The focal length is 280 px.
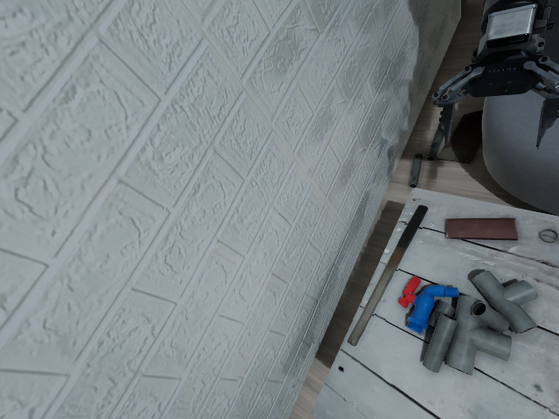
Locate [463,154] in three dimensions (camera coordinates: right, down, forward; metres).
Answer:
(0.524, -0.156, 0.795)

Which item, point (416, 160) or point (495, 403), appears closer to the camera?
point (495, 403)

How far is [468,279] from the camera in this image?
0.429 m

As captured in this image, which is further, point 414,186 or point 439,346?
point 414,186

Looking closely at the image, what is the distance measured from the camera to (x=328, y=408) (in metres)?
0.437

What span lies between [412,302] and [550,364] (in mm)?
164

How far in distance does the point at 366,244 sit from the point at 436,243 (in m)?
0.336

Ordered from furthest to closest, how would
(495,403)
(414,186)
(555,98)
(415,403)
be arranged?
(414,186) > (415,403) > (495,403) > (555,98)

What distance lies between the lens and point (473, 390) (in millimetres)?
368

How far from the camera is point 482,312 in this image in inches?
14.98

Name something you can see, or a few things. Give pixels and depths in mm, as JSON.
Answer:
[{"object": "blue tap", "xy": [418, 322], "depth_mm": 411}, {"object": "grey pipe", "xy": [435, 147], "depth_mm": 826}, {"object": "long flat blade", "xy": [406, 234], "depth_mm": 505}, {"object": "brown sanding block", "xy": [493, 230], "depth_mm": 438}, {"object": "grey tee fitting", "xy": [464, 342], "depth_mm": 371}]

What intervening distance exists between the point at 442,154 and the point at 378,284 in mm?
545

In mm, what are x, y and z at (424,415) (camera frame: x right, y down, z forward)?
(198, 281, 379)

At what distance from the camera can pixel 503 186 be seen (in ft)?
2.111

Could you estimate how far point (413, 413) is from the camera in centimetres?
38.6

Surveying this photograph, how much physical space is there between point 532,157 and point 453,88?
10.67 inches

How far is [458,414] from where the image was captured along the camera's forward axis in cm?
36.4

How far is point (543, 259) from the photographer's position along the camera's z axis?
0.398 metres
